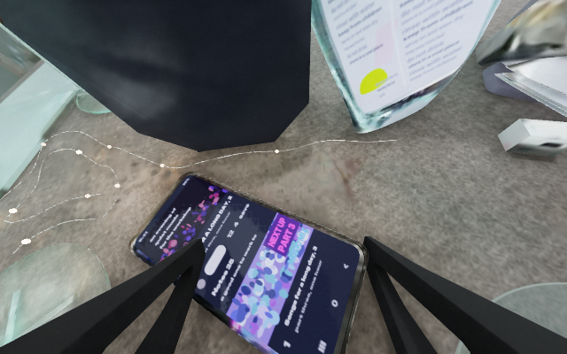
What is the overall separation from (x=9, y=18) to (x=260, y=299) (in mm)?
180

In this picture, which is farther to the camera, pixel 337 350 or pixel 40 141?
pixel 40 141

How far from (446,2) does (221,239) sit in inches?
7.54

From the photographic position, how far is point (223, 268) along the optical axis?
11.0cm

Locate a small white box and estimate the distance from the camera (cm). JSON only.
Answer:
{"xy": [550, 141], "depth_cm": 11.4}

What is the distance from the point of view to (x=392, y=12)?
101mm

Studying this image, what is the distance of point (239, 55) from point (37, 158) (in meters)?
0.286

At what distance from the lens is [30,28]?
3.22 inches

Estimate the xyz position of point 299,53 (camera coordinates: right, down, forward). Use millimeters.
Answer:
(10, -76, 108)

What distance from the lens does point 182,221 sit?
0.131 m

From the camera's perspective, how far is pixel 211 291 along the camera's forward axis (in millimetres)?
105

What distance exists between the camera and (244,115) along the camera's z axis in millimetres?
139

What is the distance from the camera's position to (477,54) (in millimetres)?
182

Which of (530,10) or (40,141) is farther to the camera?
(40,141)

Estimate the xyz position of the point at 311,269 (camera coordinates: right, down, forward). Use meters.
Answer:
(0.016, 0.055, 0.103)

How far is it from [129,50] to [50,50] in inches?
1.45

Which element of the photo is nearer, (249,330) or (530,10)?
(249,330)

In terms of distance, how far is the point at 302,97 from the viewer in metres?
0.136
